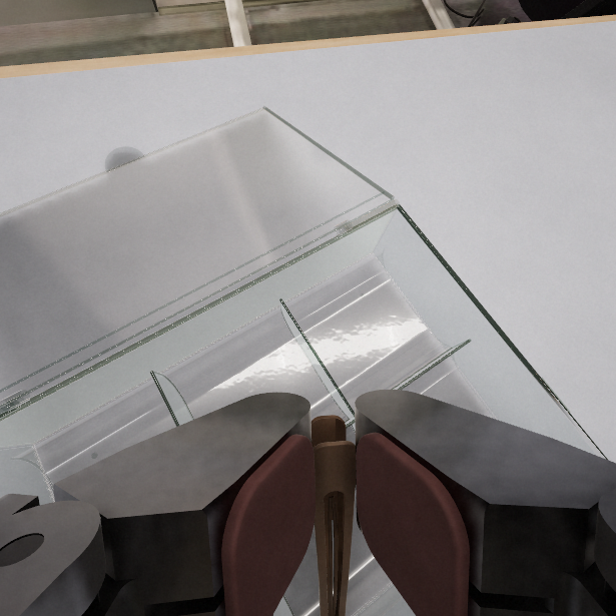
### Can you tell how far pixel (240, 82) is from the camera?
The camera is separated from pixel (240, 82) by 210 mm.

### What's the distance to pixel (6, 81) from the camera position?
From the viewpoint of this photo, pixel (6, 81) is 199 mm away.

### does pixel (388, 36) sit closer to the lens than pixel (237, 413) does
no

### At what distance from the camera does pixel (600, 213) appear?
Relative to the camera, pixel (600, 213) sits at a depth of 194 mm.

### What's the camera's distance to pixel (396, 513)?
In this image, the depth of pixel (396, 513) is roughly 65 mm.

